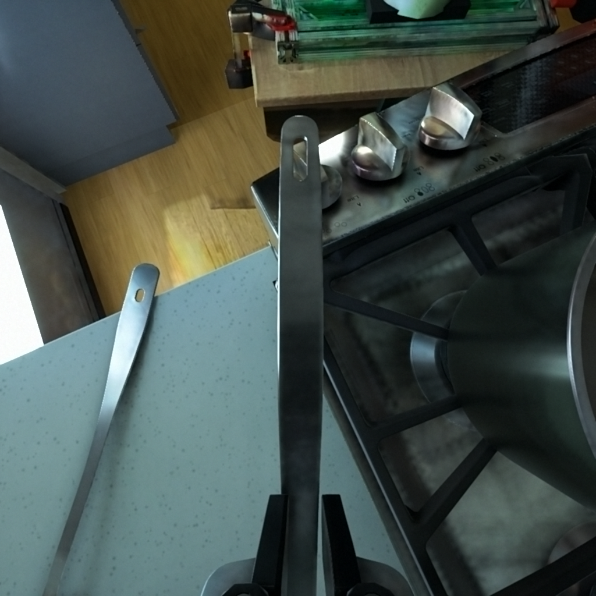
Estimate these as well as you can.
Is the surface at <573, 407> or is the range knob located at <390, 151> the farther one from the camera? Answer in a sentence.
Depth comparison of the surface at <573, 407> and the range knob located at <390, 151>: the farther is the range knob located at <390, 151>.
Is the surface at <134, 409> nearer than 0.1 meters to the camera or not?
No
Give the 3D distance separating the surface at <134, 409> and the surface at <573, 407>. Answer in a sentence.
distance from the surface at <134, 409> to the surface at <573, 407> is roughly 0.284 meters
